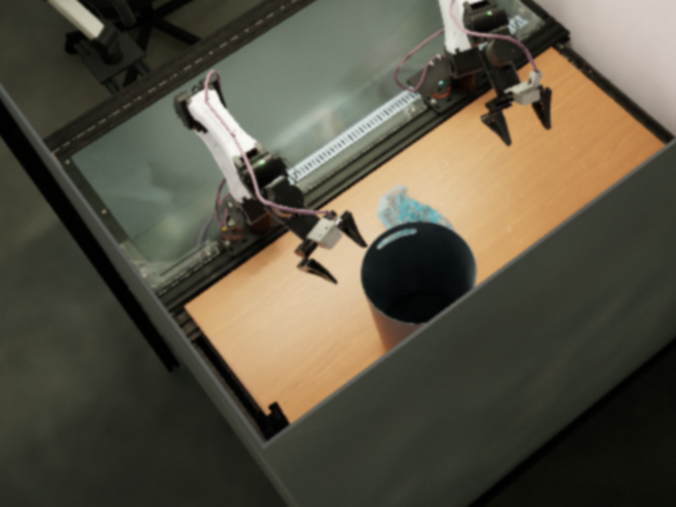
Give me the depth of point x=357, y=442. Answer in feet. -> 4.2
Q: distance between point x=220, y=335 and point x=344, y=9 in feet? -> 3.1
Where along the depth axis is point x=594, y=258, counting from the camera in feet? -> 4.4
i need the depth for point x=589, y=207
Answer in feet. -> 3.9
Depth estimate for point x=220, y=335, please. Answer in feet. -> 7.2
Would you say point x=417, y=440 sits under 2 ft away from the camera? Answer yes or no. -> no
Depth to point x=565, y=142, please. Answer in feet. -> 7.7
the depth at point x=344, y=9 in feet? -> 8.6
